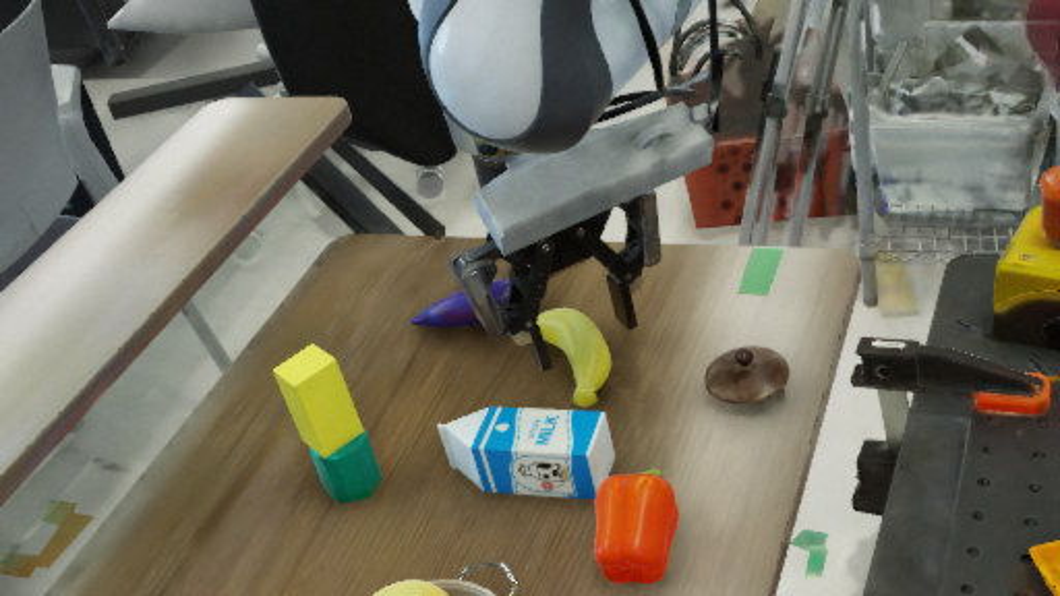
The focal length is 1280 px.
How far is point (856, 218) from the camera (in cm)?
218.2
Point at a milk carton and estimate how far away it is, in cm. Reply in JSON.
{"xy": [483, 454], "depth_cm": 78.6}
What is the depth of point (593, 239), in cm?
82.6
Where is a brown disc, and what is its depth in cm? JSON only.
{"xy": [731, 383], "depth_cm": 81.8}
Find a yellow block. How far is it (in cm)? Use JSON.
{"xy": [305, 398], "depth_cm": 77.9}
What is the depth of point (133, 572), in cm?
81.6
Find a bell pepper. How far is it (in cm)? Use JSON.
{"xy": [620, 549], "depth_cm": 70.1}
